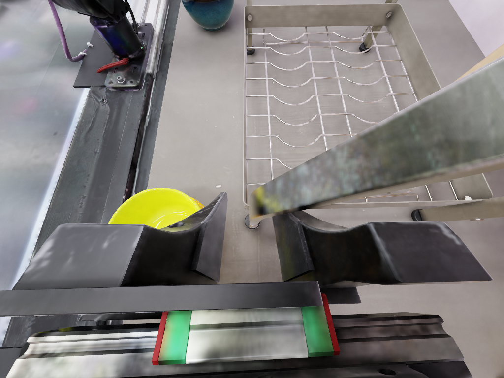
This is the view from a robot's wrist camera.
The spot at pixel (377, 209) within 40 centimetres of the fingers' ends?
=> yes
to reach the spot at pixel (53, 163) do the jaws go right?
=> no
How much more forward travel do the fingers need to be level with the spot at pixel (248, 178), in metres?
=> Something like 0.084 metres.
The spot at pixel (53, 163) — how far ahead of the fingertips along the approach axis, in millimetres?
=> 120 millimetres more.
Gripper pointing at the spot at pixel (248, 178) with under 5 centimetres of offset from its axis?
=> no
